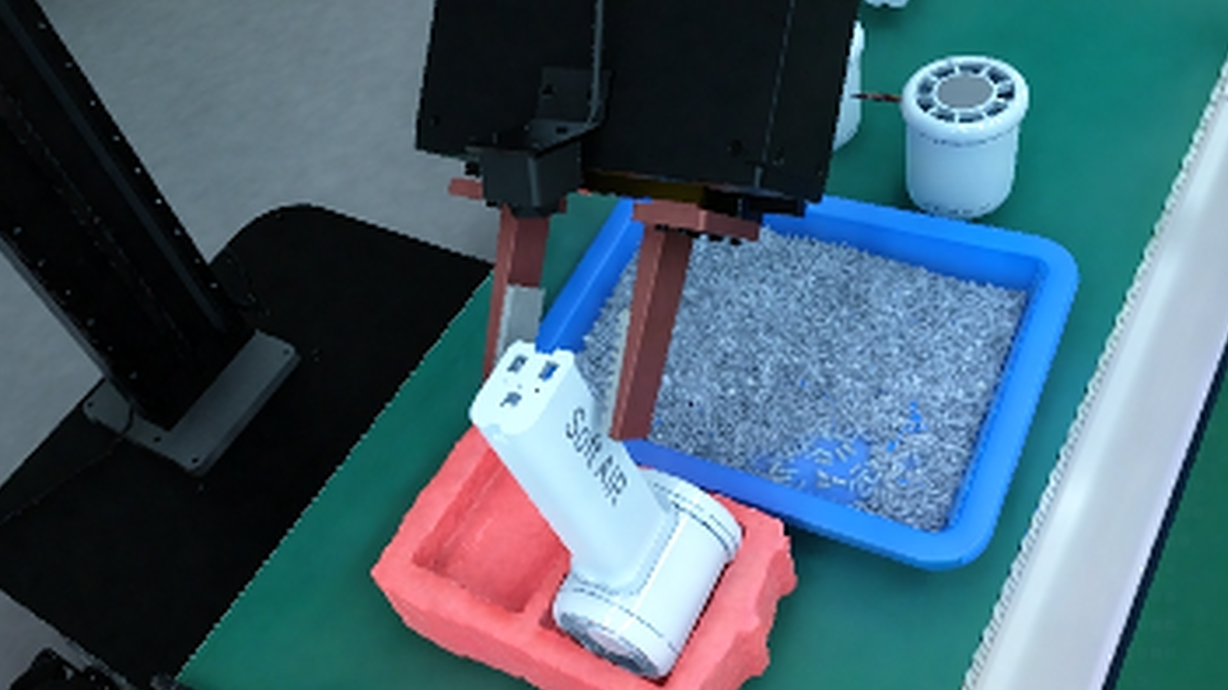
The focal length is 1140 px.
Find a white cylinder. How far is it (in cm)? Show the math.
Position in the image: (960, 113)
Edge pixels: (929, 67), (987, 213)
Size in pixels = sqrt((987 - 929)^2 + (213 - 67)^2) = 157 px
Physical size: about 7.8 cm
Distance = focal length * physical size / size in pixels = 1140 * 7.8 / 157 = 56.6 cm
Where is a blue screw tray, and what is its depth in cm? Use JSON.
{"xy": [942, 236], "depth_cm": 53.2}
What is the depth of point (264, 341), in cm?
123.8
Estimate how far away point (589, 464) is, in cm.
38.0
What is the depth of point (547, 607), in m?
0.447
